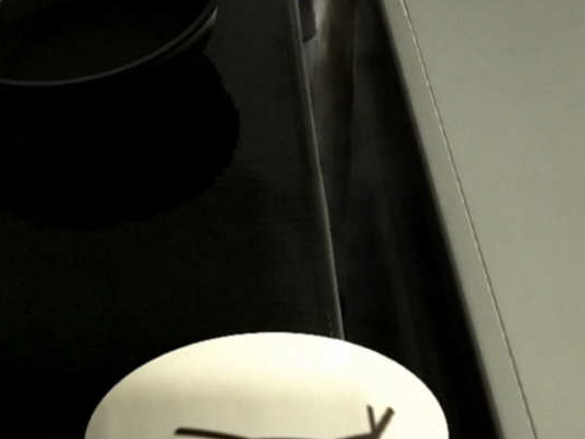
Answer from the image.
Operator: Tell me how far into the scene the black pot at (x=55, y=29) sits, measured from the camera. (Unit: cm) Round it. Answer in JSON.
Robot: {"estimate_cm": 58}
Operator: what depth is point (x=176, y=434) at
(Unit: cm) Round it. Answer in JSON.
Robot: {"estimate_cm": 14}
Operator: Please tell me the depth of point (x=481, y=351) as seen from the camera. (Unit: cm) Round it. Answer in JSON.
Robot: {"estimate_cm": 43}
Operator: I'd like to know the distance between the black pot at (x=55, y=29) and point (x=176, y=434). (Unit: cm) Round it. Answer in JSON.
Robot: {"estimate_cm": 48}
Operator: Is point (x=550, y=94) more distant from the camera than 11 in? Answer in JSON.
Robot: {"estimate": true}
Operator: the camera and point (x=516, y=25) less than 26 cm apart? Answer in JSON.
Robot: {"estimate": false}
